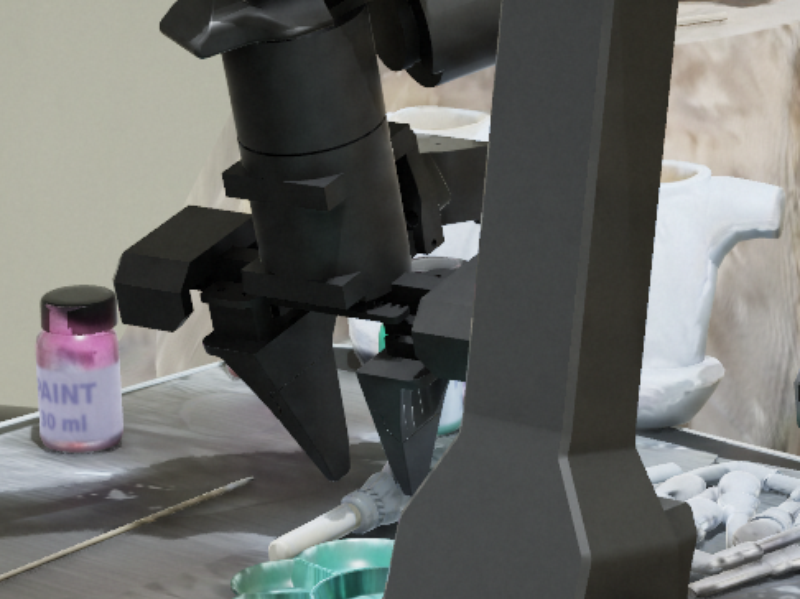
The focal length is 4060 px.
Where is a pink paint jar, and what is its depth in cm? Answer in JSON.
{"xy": [88, 403], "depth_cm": 170.0}
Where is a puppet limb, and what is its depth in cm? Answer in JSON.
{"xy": [746, 552], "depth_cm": 152.0}
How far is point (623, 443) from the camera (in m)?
1.16
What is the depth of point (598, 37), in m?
1.12
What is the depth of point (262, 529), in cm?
160.6
